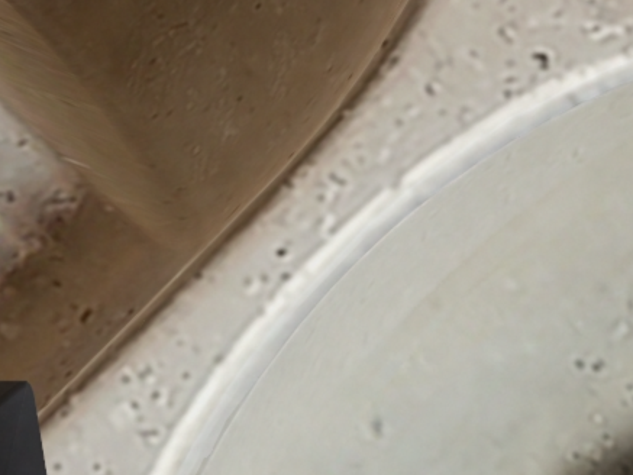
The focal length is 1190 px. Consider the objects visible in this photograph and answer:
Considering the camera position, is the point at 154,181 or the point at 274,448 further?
the point at 154,181

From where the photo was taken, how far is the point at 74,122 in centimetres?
45.6

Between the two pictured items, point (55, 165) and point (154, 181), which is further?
point (154, 181)

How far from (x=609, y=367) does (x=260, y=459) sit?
0.598 ft

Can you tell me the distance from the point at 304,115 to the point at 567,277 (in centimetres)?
11.6

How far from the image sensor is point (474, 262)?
0.400m

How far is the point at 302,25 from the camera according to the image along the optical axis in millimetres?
474

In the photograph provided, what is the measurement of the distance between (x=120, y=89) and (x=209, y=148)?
76mm

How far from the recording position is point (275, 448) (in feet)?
1.237

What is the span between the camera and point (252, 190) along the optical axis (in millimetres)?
401

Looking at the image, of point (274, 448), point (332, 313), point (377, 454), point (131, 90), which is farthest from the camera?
point (131, 90)

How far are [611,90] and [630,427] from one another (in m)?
0.225

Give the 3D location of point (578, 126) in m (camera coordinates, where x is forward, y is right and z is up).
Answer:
(0.346, 0.077, 0.033)

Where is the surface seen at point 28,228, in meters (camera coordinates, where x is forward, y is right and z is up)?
(0.389, -0.092, 0.003)

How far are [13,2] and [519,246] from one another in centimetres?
28.0

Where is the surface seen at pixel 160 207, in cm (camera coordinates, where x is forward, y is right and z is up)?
(44.1, -5.7, 1.1)

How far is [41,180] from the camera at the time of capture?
39.2cm

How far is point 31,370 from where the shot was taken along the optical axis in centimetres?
37.7

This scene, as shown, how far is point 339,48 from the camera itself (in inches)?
17.10

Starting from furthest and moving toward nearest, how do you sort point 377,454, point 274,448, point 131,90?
point 131,90 → point 377,454 → point 274,448

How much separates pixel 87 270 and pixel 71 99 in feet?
0.401

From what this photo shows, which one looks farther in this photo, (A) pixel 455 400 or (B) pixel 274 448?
(A) pixel 455 400

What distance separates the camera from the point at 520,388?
1.562 feet
